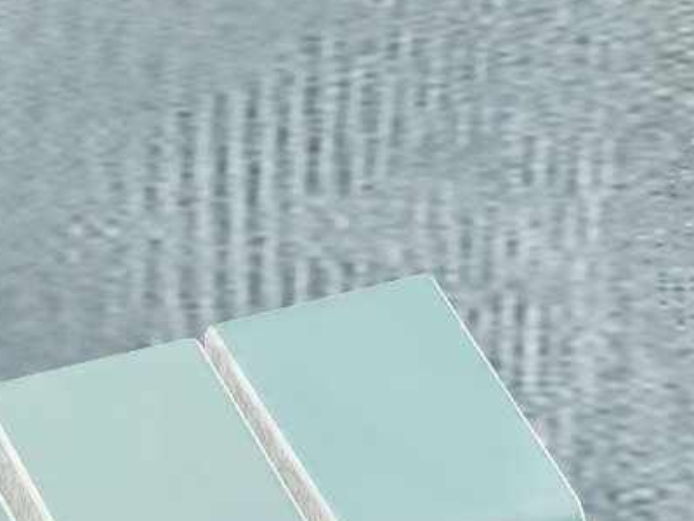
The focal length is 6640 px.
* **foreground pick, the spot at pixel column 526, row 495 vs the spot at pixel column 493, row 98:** The spot at pixel column 526, row 495.
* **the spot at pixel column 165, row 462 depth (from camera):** 56.6 centimetres.
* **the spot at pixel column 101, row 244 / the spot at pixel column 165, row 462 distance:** 8.7 centimetres.
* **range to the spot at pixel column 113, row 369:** 57.7 centimetres.
